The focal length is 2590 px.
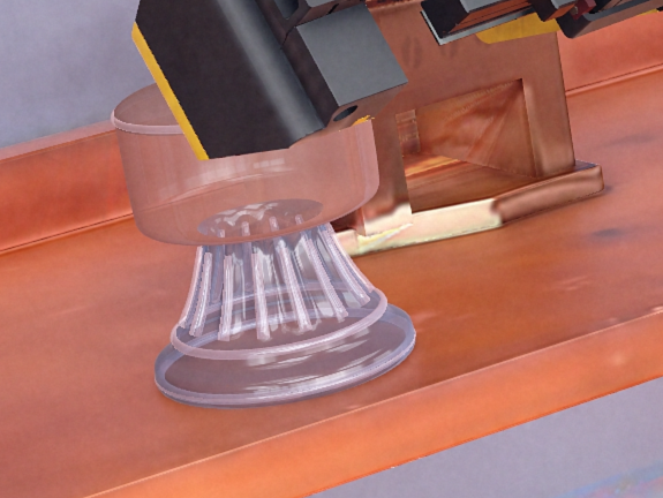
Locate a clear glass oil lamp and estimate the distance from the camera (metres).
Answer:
[269,227], 0.654 metres

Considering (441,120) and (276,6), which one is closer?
(276,6)

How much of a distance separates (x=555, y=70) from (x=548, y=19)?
25.7cm

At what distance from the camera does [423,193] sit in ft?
2.663

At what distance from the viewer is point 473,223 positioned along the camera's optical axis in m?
0.791

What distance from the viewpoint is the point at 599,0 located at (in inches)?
22.29

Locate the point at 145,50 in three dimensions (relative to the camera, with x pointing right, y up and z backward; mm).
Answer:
(-41, 44, -579)

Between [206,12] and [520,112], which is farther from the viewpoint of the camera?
[520,112]

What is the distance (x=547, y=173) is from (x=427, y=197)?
0.126 feet

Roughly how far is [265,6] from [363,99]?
0.029 meters

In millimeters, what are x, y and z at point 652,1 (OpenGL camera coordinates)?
(72, 55, -579)

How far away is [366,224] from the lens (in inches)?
30.65

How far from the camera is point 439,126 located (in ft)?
2.791

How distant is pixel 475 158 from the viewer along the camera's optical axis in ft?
2.743

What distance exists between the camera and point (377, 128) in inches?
30.52

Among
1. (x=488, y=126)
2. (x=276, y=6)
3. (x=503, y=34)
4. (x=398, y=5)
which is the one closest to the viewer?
(x=276, y=6)

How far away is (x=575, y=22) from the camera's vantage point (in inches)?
22.31
